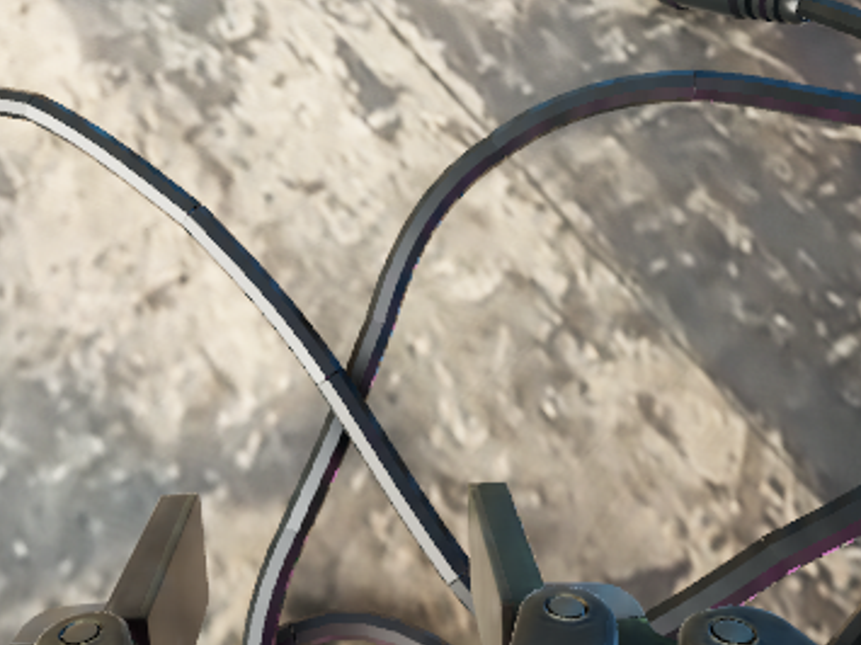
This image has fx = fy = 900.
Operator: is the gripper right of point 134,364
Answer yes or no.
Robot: yes
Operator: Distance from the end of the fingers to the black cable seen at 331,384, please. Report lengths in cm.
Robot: 6.0 cm
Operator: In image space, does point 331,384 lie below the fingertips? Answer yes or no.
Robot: no
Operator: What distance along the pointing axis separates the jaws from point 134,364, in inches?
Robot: 4.2 in
